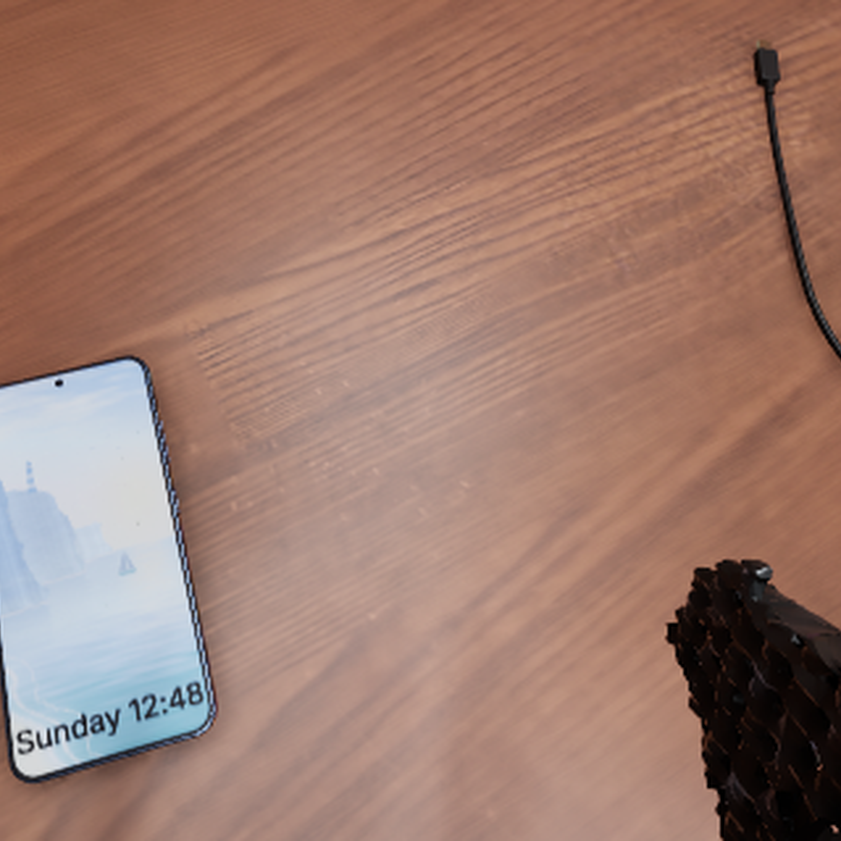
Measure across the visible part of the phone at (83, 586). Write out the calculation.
Actual size ≈ 15.8 cm
Edge pixels: (42, 373), (118, 759)
Size in pixels = √((118 - 42)² + (759 - 373)²) = 393 px
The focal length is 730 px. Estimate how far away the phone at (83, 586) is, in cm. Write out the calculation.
Distance from the camera = focal length · actual size / size in pixels = 730 · 15.8 / 393 = 29.3 cm
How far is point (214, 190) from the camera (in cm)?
36.0
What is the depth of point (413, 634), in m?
0.293
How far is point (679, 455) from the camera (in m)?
0.325
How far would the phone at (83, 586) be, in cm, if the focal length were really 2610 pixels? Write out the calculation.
Distance from the camera = focal length · actual size / size in pixels = 2610 · 15.8 / 393 = 104.9 cm
